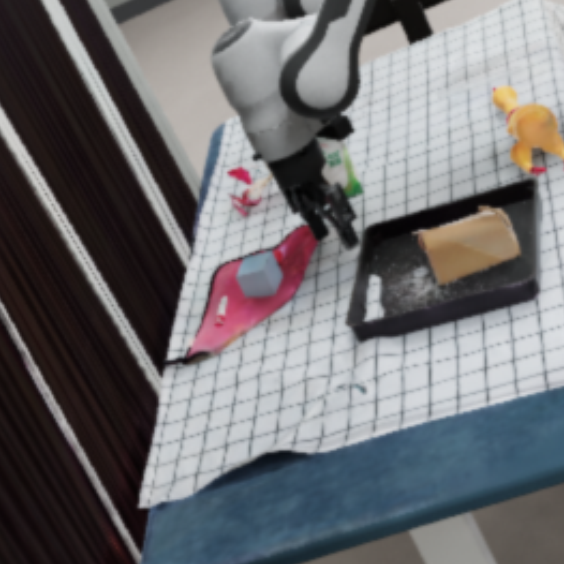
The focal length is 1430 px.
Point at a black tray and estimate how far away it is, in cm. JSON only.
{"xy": [395, 264], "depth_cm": 218.7}
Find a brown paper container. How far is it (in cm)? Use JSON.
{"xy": [451, 249], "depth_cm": 205.0}
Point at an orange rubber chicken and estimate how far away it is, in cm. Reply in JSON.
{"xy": [528, 123], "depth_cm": 223.5}
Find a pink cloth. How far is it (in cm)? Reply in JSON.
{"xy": [234, 320], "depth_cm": 226.6}
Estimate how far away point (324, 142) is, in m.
2.362
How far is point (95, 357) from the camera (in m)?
2.681
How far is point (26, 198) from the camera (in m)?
2.656
